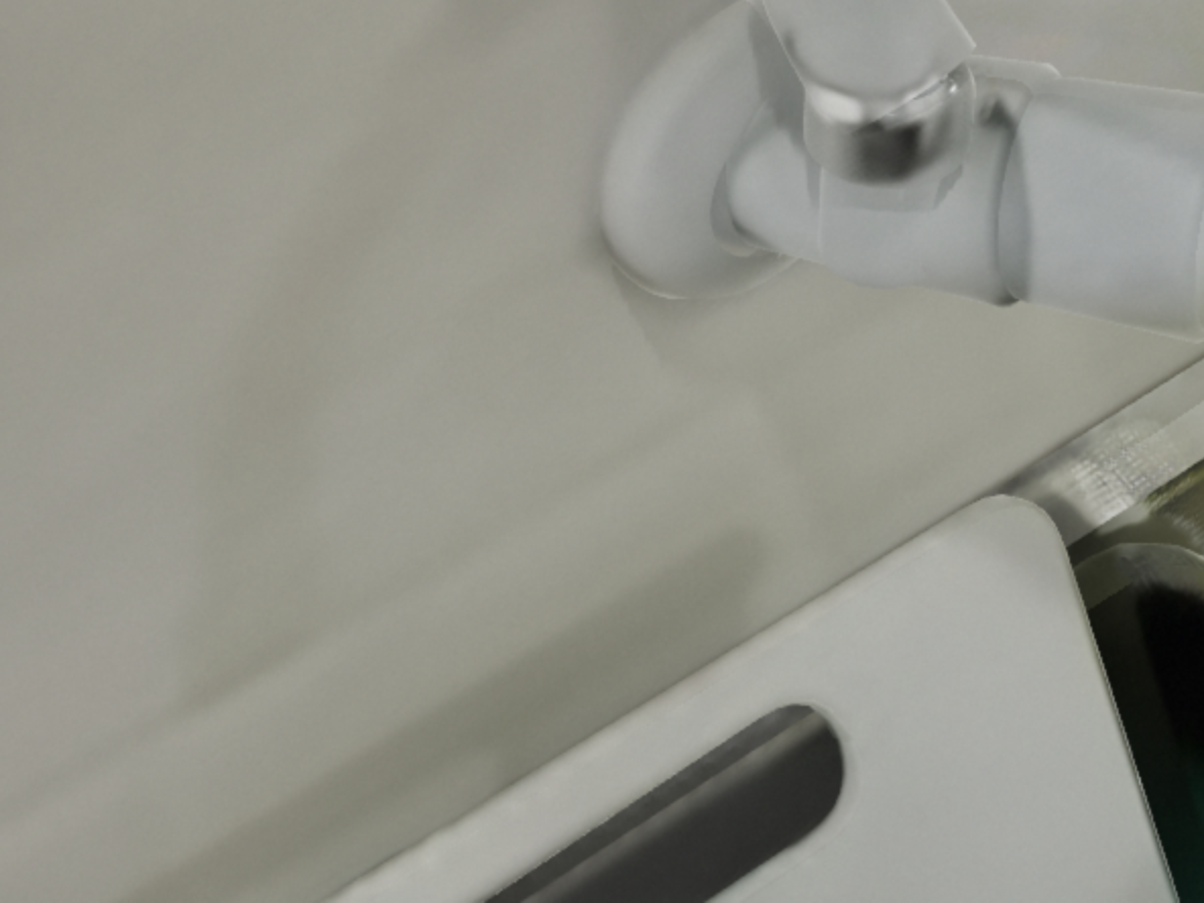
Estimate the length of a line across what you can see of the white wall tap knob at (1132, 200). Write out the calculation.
Physical span ≈ 3.8 cm
Edge pixels: (1108, 321), (1155, 87)
Span in pixels = √((1155 − 1108)² + (321 − 87)²) = 239 px
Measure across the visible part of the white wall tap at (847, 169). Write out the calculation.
Physical span ≈ 6.4 cm
Edge pixels: (620, 128), (1000, 197)
Span in pixels = √((1000 − 620)² + (197 − 128)²) = 386 px
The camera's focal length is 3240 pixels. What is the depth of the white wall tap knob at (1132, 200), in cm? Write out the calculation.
Depth = focal length × physical span ÷ span in pixels = 3240 × 3.8 ÷ 239 = 51.5 cm
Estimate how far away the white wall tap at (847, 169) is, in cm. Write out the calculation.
Depth = focal length × physical span ÷ span in pixels = 3240 × 6.4 ÷ 386 = 53.7 cm
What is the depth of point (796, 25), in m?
0.50
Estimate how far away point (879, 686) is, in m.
0.61
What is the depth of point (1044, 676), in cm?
63.8
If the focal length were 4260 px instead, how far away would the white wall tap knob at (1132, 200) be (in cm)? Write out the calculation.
Depth = focal length × physical span ÷ span in pixels = 4260 × 3.8 ÷ 239 = 67.7 cm
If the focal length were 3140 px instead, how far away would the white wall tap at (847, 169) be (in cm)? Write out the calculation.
Depth = focal length × physical span ÷ span in pixels = 3140 × 6.4 ÷ 386 = 52.1 cm
